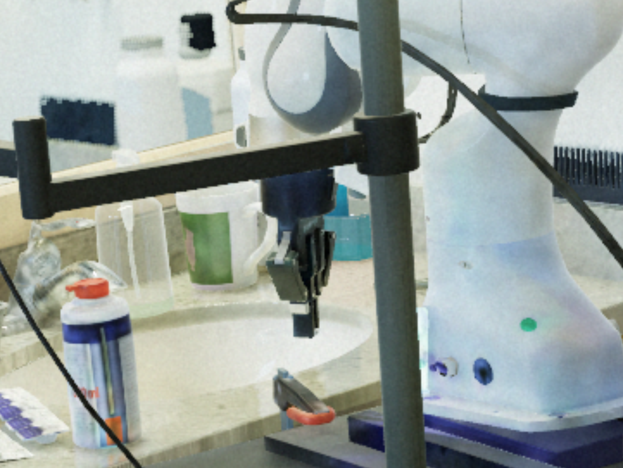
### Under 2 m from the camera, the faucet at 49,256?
no

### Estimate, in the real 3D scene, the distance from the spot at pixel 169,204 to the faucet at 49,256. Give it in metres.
I'd say 0.24 m.

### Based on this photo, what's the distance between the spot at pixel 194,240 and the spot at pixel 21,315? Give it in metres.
roughly 0.22 m

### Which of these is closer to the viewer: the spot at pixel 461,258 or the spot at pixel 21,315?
The spot at pixel 461,258.

